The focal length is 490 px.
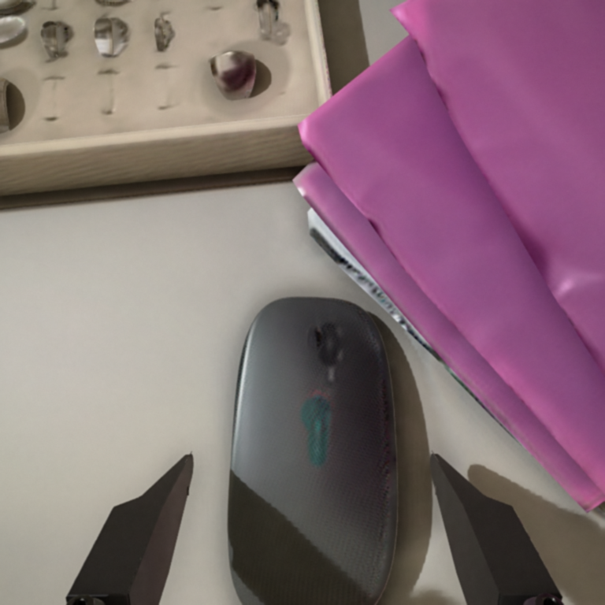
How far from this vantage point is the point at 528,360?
0.469 ft

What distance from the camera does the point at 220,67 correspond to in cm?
18.3

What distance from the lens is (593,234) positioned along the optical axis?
0.387 feet

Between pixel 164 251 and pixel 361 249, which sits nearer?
pixel 361 249

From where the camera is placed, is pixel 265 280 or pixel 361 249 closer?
pixel 361 249

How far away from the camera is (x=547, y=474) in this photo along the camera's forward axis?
0.179 meters

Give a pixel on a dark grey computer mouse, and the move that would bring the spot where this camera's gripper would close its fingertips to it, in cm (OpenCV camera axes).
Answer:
[319,458], offset (0.3, 0.1, -0.4)

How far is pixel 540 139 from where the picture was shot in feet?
0.391

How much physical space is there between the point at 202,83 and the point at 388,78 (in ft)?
0.250

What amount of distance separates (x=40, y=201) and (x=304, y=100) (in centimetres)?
11.8

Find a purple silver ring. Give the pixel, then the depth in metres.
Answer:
(227, 66), 0.183 metres

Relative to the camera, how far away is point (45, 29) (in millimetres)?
192

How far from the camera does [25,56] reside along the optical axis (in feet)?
0.642

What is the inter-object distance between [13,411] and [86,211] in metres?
0.084

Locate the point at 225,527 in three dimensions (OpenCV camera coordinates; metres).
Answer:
(-0.027, 0.080, 0.174)

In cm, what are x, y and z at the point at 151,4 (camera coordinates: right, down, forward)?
(-6.2, -12.3, 20.2)

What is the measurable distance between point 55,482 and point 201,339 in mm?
73

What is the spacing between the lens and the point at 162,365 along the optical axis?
189mm

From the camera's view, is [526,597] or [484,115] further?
[484,115]
